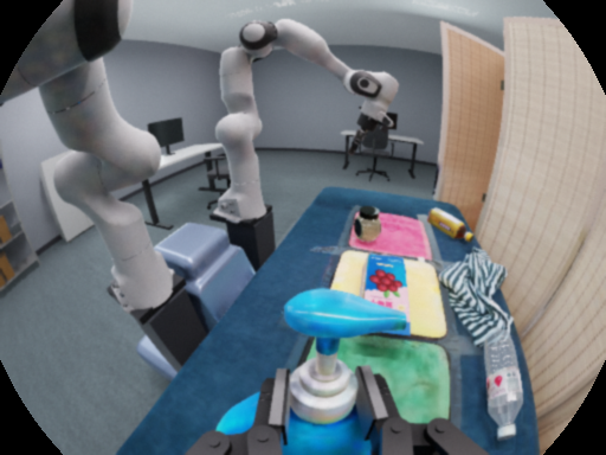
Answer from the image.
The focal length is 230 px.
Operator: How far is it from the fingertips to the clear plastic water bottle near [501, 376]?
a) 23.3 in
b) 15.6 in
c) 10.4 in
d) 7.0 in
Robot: b
